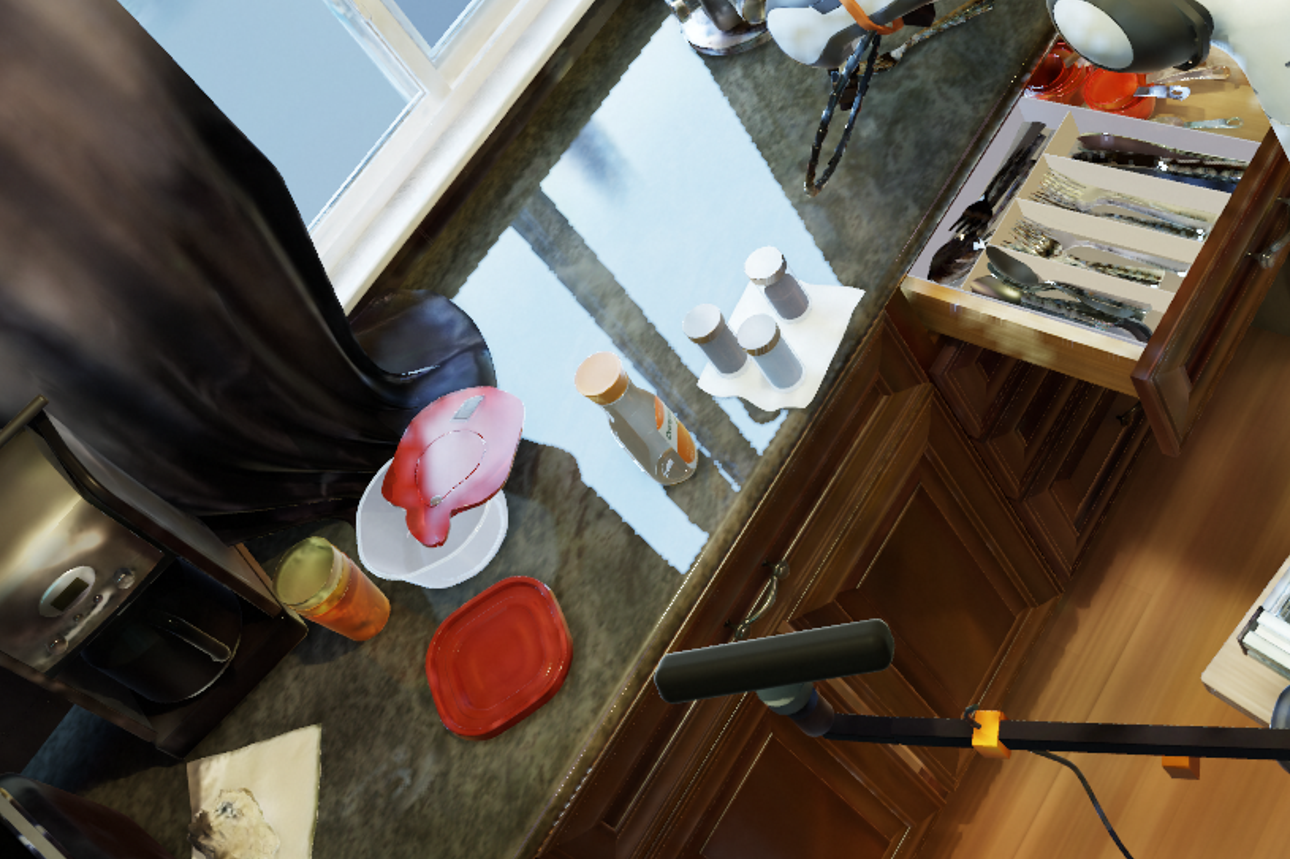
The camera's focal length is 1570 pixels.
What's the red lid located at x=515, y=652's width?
0.16 meters

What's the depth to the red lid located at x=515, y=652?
1.60 meters

